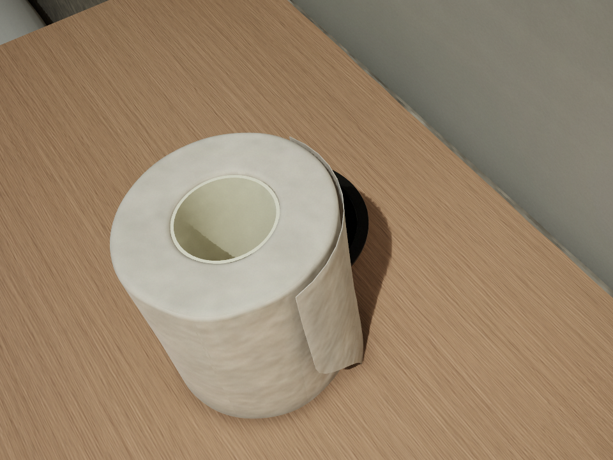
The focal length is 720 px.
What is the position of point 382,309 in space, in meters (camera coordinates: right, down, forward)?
(0.036, 0.038, 0.337)

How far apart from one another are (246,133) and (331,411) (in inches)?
4.94

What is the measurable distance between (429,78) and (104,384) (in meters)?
0.22

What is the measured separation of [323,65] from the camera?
0.44 metres

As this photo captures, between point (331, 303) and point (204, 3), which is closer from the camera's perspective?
point (331, 303)

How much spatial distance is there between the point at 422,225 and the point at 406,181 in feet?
0.10

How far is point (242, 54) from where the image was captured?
0.45 m

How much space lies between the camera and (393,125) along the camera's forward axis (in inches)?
15.96

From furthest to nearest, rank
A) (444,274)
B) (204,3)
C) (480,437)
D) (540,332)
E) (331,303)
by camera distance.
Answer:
(204,3) → (444,274) → (540,332) → (480,437) → (331,303)

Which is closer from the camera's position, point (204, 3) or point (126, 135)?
point (126, 135)

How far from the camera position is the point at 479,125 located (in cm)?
36.2

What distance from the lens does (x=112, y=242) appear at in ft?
0.82

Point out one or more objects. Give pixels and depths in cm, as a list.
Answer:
- toilet paper roll (274,248): 24.1 cm

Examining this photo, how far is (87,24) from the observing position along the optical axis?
1.555ft

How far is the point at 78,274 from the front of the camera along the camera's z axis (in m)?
0.36

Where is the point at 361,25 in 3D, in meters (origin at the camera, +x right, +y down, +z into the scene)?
(0.032, -0.119, 0.415)

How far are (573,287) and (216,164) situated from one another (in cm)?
18.4

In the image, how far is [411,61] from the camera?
1.268 feet
